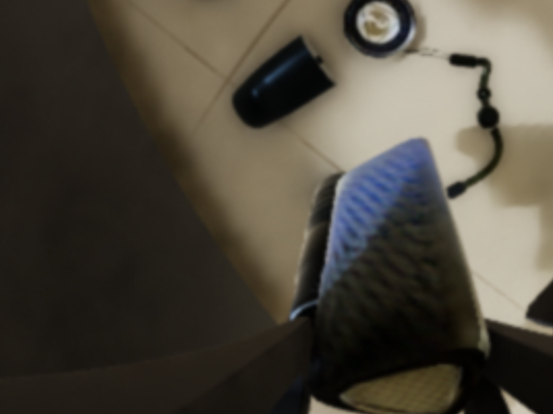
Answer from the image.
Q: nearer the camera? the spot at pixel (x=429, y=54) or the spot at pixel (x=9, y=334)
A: the spot at pixel (x=9, y=334)
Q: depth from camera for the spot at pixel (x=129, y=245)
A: ~8.9 inches
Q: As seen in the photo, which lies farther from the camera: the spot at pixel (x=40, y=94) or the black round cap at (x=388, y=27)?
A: the black round cap at (x=388, y=27)
